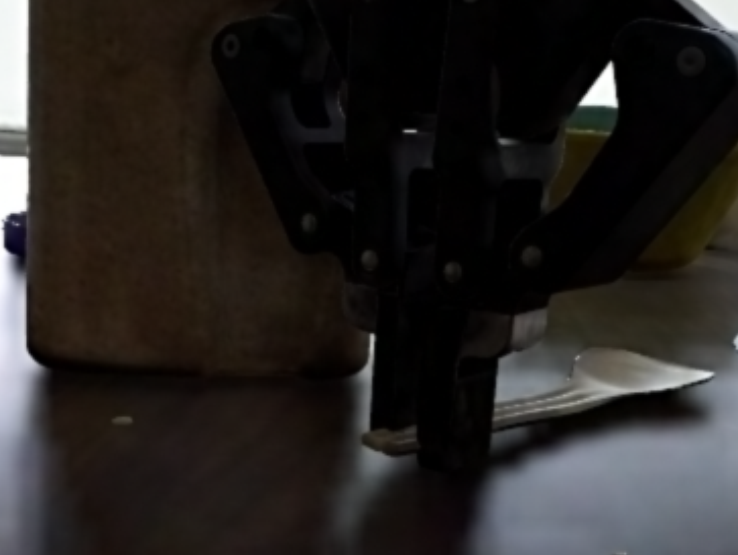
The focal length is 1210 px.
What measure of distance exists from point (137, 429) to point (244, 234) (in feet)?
0.237

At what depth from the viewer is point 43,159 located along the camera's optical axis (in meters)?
0.323

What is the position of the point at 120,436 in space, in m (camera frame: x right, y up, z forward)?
(-0.059, -0.038, 0.284)

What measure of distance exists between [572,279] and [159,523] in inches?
3.68

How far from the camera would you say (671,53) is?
0.224m

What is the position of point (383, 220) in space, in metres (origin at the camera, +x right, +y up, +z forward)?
(0.003, 0.012, 0.266)

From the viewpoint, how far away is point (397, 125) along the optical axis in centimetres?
26.1

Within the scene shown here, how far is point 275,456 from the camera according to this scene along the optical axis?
0.278 meters

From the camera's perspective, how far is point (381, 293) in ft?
0.894

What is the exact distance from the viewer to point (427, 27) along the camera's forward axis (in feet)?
0.843

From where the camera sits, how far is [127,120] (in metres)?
0.321

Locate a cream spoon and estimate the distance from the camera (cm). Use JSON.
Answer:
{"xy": [641, 375], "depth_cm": 36.5}

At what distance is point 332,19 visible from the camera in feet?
0.896

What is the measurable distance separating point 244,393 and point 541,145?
11.5cm
